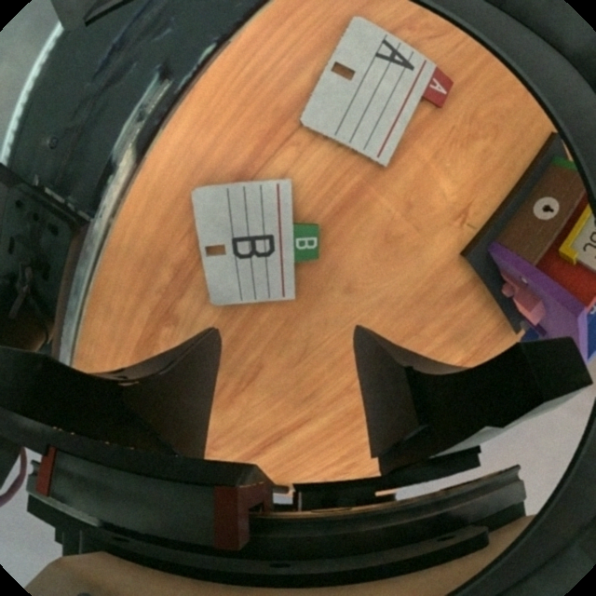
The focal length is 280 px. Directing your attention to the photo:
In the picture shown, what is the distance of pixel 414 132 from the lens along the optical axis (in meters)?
0.147

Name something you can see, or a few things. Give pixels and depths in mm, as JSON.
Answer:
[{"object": "pink block", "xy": [528, 300], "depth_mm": 159}, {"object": "card", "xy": [389, 72], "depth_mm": 121}]

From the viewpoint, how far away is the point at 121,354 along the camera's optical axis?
215 mm

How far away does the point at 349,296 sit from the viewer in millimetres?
209

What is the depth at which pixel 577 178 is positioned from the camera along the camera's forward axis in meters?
0.121

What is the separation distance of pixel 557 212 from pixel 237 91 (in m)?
0.238

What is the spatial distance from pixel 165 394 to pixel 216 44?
18.3 cm

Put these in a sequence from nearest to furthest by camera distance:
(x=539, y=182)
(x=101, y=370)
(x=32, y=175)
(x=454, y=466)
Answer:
1. (x=454, y=466)
2. (x=32, y=175)
3. (x=539, y=182)
4. (x=101, y=370)

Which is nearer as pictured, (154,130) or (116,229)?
(154,130)

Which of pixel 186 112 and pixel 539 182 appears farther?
pixel 539 182

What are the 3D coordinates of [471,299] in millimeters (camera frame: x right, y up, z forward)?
(167, -1, 228)

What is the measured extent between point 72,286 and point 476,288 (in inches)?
14.45

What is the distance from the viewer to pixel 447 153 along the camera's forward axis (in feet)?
0.509

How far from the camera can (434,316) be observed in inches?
9.14

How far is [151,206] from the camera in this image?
154 millimetres

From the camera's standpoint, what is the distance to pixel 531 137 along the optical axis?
0.478 ft

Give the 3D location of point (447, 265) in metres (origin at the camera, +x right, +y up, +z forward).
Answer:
(0.124, 0.027, 0.205)

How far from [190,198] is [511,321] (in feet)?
1.078
